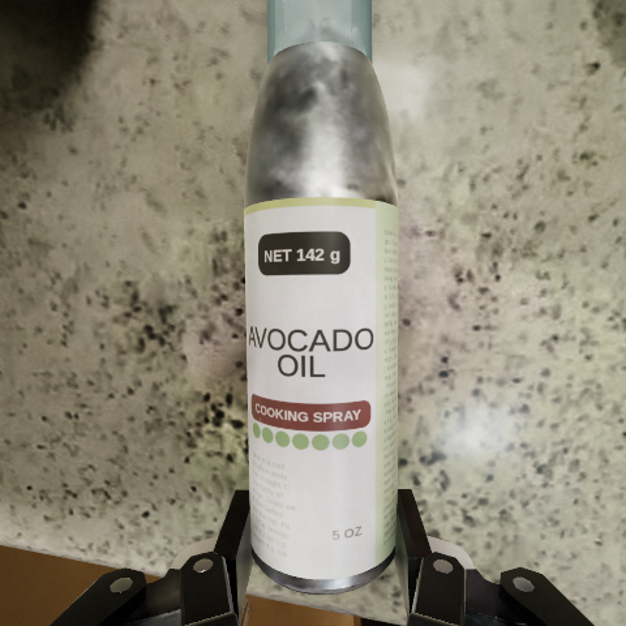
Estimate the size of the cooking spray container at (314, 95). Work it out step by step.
True size ~ 16.4 cm
Opposite edges: (321, 41), (321, 594)
Size in pixels = 594 - 41 = 553 px
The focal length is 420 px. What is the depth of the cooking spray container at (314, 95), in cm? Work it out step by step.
Distance = focal length * true size / size in pixels = 420 * 16.4 / 553 = 12.5 cm
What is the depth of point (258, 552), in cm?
13.6
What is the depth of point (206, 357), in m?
0.179
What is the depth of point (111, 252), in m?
0.173
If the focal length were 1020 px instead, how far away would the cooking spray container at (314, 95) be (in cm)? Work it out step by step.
Distance = focal length * true size / size in pixels = 1020 * 16.4 / 553 = 30.2 cm
